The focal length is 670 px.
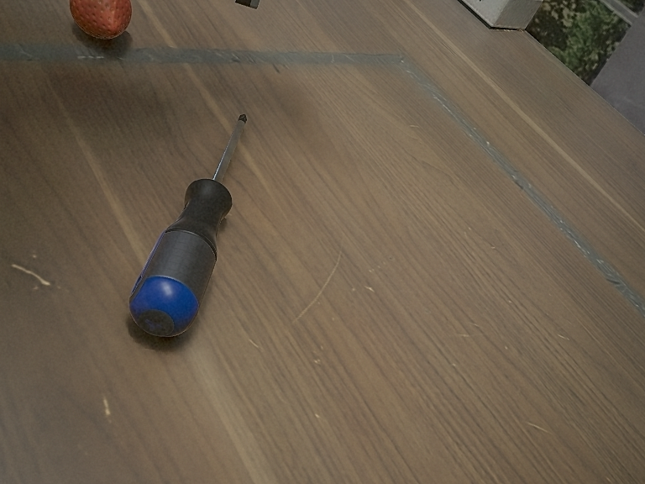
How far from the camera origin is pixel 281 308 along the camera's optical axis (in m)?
0.39

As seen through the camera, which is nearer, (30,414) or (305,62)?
(30,414)

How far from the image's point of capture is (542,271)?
506 mm

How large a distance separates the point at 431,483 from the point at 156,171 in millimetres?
246

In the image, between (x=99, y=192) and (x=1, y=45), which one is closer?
(x=99, y=192)

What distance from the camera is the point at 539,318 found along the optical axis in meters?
0.47

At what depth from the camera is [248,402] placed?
33.4 cm

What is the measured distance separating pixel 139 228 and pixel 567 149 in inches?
17.94

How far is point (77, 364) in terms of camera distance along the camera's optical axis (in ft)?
1.03

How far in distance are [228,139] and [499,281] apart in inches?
8.51

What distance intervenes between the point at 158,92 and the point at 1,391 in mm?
260

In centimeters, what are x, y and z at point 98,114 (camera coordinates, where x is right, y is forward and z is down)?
(-14.7, 44.3, -8.4)

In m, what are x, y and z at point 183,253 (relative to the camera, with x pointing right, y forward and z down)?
(-0.070, 0.339, 0.006)

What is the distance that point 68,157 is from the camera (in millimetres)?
406

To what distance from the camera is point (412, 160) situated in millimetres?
549

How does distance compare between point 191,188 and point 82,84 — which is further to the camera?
point 82,84

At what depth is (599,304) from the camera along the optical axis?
0.50 metres
